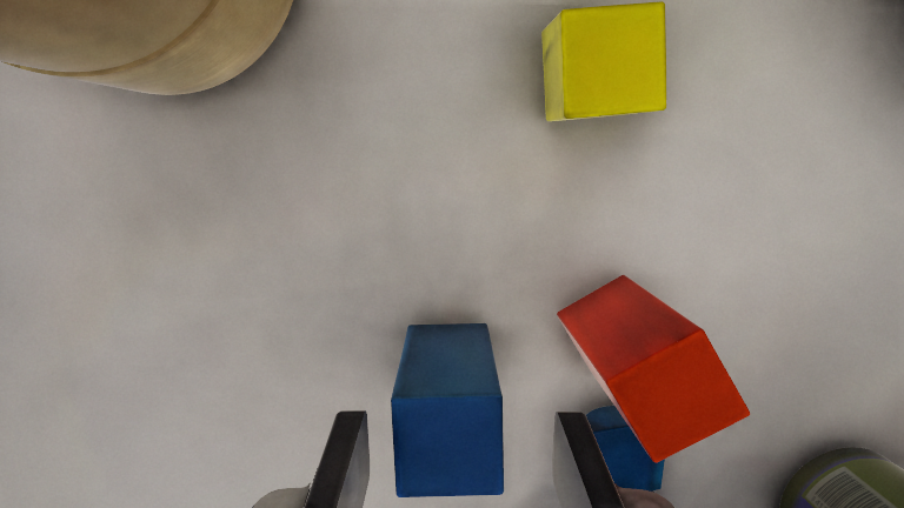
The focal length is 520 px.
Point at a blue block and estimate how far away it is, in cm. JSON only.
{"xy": [447, 393], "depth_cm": 13.9}
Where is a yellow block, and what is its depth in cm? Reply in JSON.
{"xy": [620, 71], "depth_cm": 14.9}
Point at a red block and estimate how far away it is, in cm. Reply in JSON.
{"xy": [636, 343], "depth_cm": 14.7}
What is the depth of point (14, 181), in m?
0.181
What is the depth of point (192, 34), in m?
0.129
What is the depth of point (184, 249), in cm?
18.7
